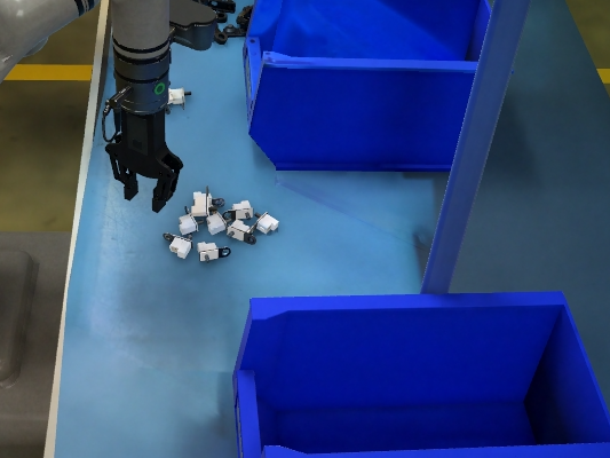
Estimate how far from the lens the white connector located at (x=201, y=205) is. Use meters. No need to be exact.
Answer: ~1.3 m
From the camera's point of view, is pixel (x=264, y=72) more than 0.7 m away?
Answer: Yes
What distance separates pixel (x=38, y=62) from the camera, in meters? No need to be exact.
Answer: ~2.9 m
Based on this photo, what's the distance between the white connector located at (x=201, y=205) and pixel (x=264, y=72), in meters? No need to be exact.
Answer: ~0.2 m
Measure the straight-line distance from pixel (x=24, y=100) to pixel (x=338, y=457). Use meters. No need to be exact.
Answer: ~2.1 m
